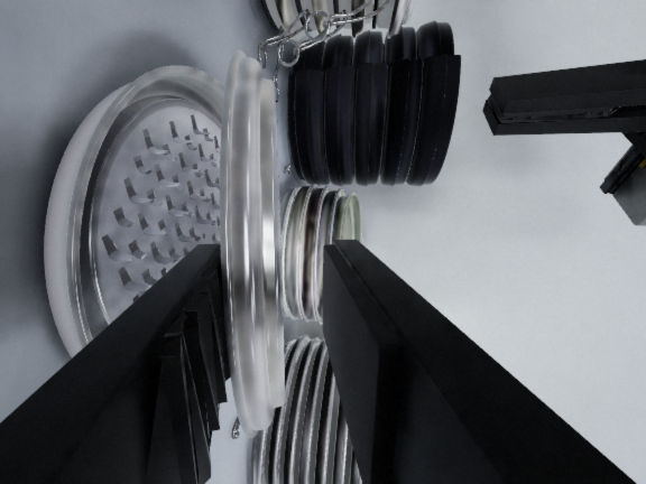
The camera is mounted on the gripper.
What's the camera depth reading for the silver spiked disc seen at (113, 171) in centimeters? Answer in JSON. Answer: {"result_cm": 8.0}
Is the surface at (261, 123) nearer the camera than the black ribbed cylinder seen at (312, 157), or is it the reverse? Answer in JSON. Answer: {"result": "surface at (261, 123)"}
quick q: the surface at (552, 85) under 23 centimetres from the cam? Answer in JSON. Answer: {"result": true}
